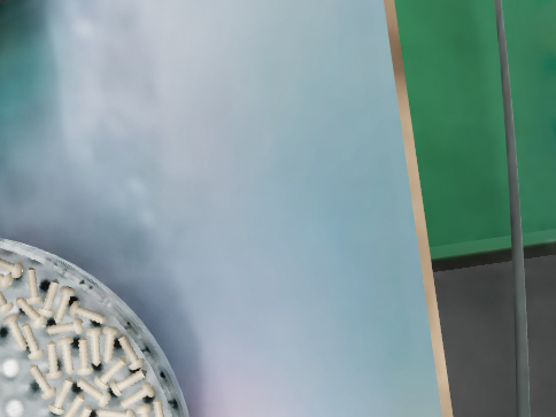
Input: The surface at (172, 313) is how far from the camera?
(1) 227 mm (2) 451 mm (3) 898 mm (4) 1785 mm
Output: (1) 227 mm
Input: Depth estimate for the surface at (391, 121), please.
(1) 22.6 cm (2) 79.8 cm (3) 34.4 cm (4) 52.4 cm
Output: (1) 22.6 cm
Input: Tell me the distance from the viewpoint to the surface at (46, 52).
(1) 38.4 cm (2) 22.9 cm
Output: (2) 22.9 cm
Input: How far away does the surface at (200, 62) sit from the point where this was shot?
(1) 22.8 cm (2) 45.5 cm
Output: (1) 22.8 cm
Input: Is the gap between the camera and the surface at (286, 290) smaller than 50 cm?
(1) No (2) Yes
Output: (2) Yes
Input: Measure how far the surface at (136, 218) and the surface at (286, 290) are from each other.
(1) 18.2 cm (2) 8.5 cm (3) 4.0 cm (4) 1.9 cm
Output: (3) 4.0 cm
